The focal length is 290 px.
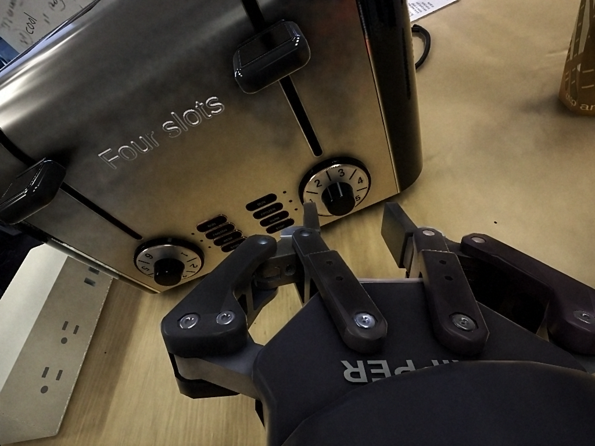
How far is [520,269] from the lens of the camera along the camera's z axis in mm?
102

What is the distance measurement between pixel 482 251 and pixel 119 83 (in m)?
0.175

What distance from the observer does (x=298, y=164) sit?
0.605 ft

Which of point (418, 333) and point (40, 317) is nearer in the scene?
point (418, 333)

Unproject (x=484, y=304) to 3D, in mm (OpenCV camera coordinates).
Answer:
(76, 33, 118)

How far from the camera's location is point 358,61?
0.145m

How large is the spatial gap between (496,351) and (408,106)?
0.475 feet

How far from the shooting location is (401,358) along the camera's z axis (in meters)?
0.072

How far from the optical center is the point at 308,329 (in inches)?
3.20

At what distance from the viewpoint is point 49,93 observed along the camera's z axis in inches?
5.40

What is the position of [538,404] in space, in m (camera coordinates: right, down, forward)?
(0.030, 0.022, 0.035)

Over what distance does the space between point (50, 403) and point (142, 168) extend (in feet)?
0.726

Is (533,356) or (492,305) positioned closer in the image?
(533,356)

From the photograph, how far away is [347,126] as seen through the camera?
0.559 feet

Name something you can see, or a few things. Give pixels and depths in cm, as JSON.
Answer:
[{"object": "black power cord", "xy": [423, 58], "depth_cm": 32.0}]

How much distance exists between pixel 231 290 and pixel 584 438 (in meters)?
0.081

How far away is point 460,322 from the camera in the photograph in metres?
0.075

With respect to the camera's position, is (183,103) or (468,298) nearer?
(468,298)
